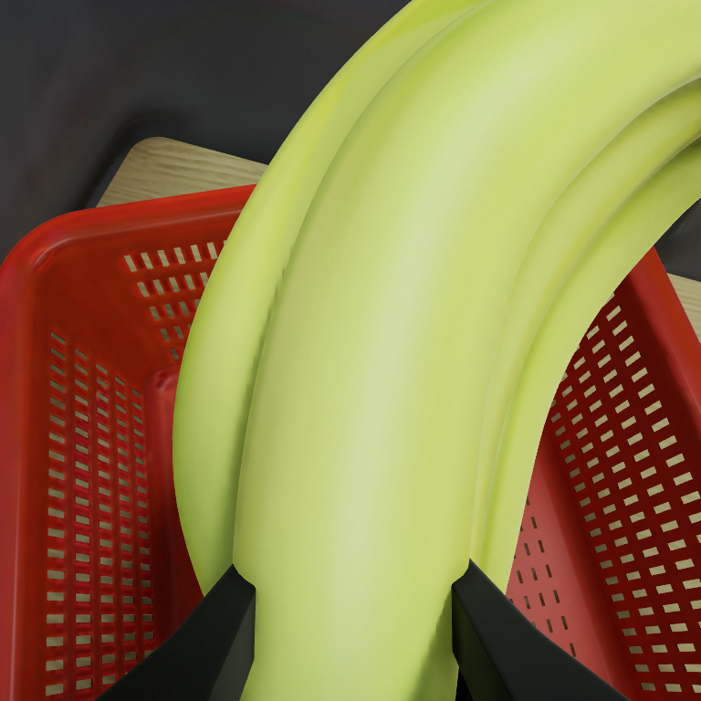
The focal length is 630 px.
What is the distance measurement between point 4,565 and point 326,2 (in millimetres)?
287

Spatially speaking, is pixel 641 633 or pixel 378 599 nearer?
pixel 378 599

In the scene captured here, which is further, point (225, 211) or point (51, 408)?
point (225, 211)

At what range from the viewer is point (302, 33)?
1.097 feet

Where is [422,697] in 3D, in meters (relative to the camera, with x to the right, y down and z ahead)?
(0.009, 0.045, 0.081)

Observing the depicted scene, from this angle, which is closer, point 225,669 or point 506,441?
point 225,669

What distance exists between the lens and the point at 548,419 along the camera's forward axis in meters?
0.329

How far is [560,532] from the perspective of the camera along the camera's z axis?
31.4cm

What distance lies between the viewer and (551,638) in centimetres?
29.3

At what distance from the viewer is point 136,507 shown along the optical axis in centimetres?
29.4

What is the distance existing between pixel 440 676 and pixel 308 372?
0.144 ft

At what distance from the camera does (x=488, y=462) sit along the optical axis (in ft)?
0.406

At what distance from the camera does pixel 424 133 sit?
0.290 ft

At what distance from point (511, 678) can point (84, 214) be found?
0.254 metres

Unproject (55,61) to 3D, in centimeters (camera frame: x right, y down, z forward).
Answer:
(-14.9, -14.6, 31.6)

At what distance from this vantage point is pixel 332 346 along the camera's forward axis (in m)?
0.084

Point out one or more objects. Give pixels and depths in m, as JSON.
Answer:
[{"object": "red plastic basket", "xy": [54, 291], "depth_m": 0.263}]

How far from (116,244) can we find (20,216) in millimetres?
96
